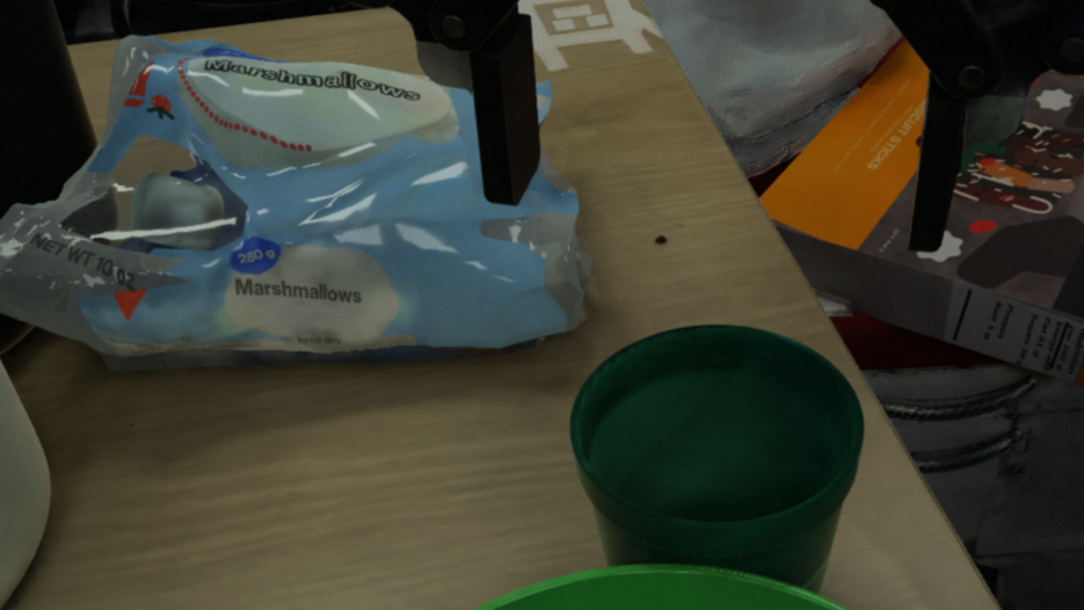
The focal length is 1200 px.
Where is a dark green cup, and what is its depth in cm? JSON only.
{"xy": [718, 477], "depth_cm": 36.3}
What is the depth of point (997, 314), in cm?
72.5
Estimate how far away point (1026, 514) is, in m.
0.90
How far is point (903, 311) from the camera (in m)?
0.76
